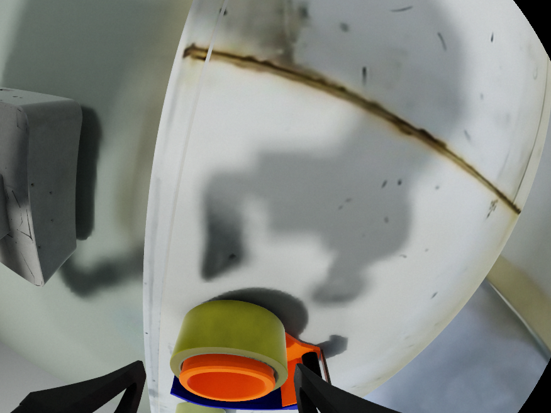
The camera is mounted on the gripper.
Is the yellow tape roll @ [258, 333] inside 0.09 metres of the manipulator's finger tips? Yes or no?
Yes.

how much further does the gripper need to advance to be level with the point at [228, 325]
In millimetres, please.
41 millimetres.

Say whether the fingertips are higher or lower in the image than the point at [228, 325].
Lower.

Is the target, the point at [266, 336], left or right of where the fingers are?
Right.

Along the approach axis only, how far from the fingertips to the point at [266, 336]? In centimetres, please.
4.0 centimetres.

